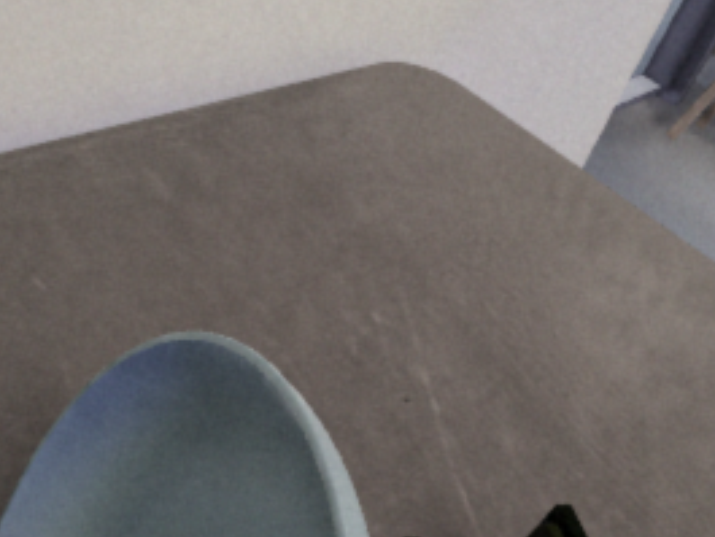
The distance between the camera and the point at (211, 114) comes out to 26 in.
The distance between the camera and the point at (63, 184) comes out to 21 in.
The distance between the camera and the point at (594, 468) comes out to 19 in.
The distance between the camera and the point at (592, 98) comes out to 51 in.
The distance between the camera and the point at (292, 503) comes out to 9 in.
